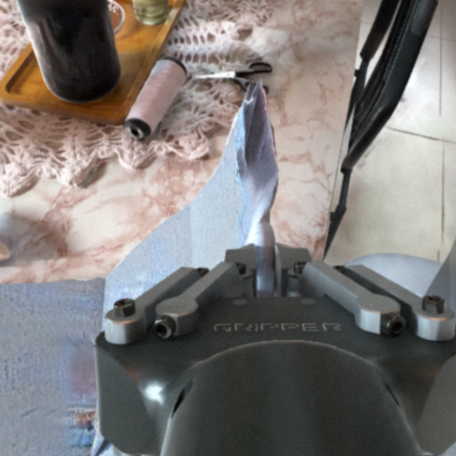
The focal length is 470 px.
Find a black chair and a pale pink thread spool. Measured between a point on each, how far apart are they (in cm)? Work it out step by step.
Black chair: pixel (416, 29), depth: about 64.6 cm
Pale pink thread spool: pixel (170, 68), depth: about 69.9 cm
Gap across the image: about 34.6 cm
Depth gap = 69.9 - 64.6 = 5.3 cm
Total distance = sqrt(gap across the image^2 + depth gap^2) = sqrt(34.6^2 + 5.3^2) = 35.0 cm
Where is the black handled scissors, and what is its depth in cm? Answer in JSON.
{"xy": [221, 74], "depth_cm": 75.9}
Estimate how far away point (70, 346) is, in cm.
49.5
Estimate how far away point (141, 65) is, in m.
0.761
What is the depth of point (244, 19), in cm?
85.9
